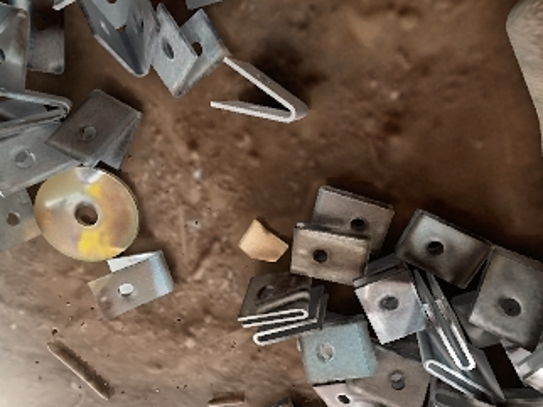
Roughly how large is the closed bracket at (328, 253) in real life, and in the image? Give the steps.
Real span ≈ 4.1 cm
Edge pixels: (293, 247), (367, 260)
Span in pixels = √((367 - 293)² + (260 - 247)²) = 75 px
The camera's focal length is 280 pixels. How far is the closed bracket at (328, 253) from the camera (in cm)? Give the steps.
Distance from the camera = focal length · real span / span in pixels = 280 · 4.1 / 75 = 15.3 cm
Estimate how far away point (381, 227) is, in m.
0.155
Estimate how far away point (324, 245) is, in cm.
15.5
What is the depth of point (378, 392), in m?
0.161
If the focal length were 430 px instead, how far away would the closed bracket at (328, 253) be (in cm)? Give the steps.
Distance from the camera = focal length · real span / span in pixels = 430 · 4.1 / 75 = 23.5 cm
